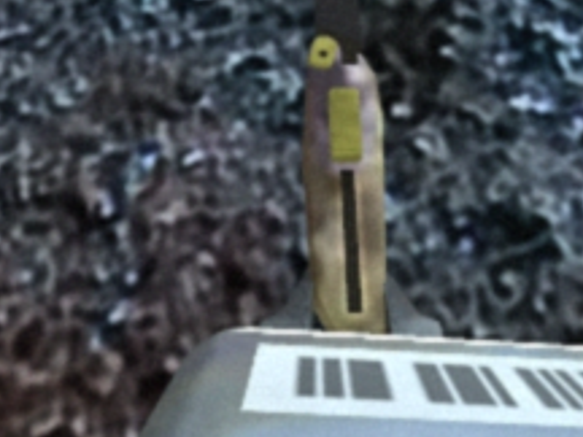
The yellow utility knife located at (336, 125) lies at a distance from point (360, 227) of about 0.034 m.
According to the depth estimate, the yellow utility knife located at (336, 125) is 0.188 m from the camera.
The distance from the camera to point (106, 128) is 0.219 m.
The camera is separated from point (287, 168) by 0.209 m.
